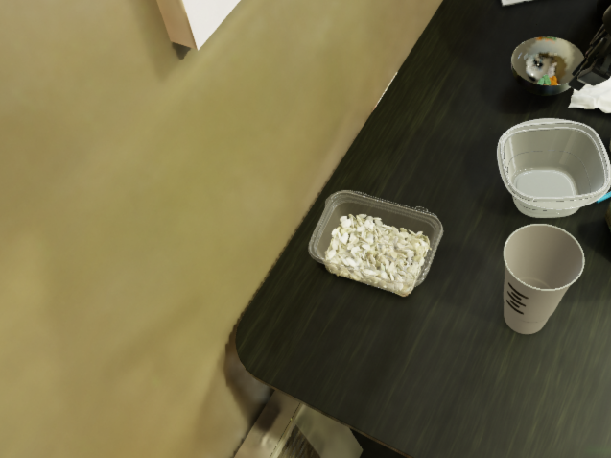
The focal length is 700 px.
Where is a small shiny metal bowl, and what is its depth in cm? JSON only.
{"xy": [538, 63], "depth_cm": 128.3}
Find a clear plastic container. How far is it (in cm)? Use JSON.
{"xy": [562, 177], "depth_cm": 115.0}
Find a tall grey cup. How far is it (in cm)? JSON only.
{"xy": [541, 266], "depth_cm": 97.1}
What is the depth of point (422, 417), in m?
0.963
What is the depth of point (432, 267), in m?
1.092
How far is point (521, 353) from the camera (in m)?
0.994
